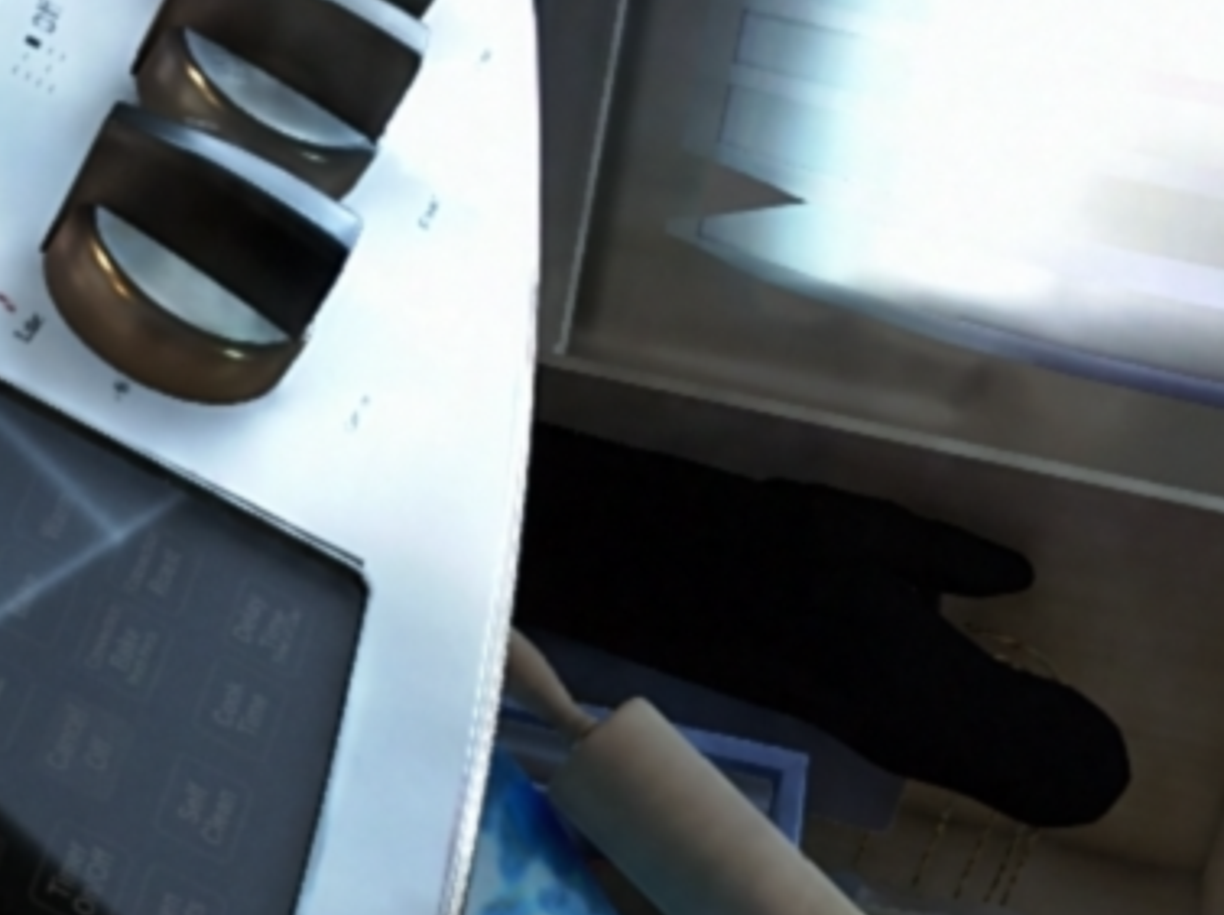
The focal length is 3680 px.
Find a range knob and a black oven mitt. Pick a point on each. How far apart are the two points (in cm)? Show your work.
Range knob: pixel (147, 270), depth ≈ 68.5 cm
Black oven mitt: pixel (738, 601), depth ≈ 162.9 cm
Difference in the image plane ≈ 23.2 cm
Depth difference = 162.9 - 68.5 = 94.4 cm
Distance = √(difference in the image plane² + depth difference²) = √(23.2² + 94.4²) = 97.2 cm
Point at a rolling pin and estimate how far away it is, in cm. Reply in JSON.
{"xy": [686, 822], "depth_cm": 148.3}
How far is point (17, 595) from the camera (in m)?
0.637
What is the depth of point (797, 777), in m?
1.594
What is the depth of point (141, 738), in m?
0.626
